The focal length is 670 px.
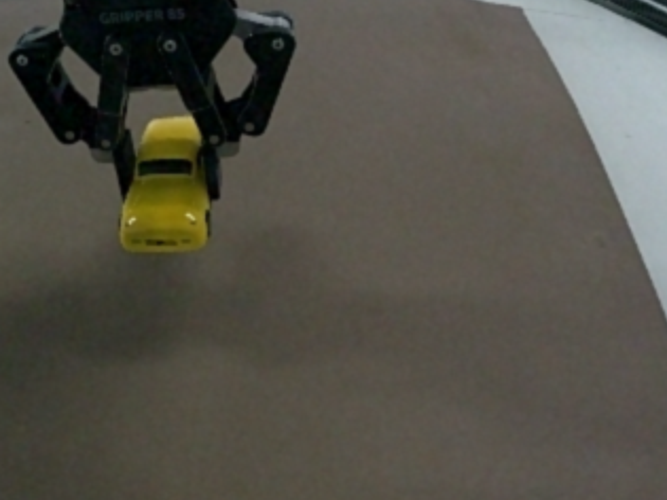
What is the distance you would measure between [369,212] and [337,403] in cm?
15.3

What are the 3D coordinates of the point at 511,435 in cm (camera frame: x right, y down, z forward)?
(9.6, 9.8, 33.9)

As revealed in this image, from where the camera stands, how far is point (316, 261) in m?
0.419

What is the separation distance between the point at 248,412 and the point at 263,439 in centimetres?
1.8

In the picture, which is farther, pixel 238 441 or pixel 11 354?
pixel 11 354

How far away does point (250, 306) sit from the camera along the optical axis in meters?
0.391

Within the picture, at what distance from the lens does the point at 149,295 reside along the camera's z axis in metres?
0.391

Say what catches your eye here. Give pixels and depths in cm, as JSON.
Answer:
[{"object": "yellow toy car", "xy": [174, 193], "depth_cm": 33.1}]

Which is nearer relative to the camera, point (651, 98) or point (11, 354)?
point (11, 354)

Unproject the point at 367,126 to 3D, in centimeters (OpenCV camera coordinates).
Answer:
(2.7, -9.9, 52.8)

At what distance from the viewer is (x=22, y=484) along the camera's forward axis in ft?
0.975

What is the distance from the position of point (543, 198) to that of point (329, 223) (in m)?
0.164

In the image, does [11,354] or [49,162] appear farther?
[49,162]

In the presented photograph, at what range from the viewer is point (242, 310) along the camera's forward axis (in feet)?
1.273

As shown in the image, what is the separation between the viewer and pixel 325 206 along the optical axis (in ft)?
1.498

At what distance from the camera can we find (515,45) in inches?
25.72

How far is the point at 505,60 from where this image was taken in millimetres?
627

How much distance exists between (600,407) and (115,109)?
0.305 m
